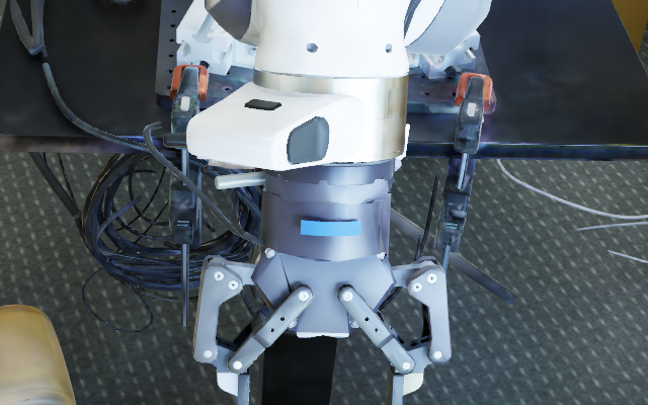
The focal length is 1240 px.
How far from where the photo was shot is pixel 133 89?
110.9cm

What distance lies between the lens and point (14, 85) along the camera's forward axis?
3.612ft

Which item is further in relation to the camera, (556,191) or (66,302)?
(556,191)

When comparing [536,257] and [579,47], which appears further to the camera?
[536,257]

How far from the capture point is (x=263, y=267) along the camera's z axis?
2.354 ft

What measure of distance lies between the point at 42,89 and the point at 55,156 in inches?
43.67

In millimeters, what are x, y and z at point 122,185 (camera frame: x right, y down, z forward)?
(-347, -29, 2137)

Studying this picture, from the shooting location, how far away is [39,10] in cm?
117.1

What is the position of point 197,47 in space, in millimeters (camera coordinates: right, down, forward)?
(-111, -137, 1100)

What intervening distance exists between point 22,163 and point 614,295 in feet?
3.374

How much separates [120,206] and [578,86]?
110.5cm

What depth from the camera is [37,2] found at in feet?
3.869

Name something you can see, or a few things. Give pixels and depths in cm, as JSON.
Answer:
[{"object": "cord", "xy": [97, 132], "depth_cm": 104.6}]

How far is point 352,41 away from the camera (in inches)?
26.19

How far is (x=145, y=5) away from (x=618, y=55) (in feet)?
1.522

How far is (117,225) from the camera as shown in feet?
6.754

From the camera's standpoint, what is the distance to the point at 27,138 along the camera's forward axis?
104.9 centimetres

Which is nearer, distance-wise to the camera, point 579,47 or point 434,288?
point 434,288
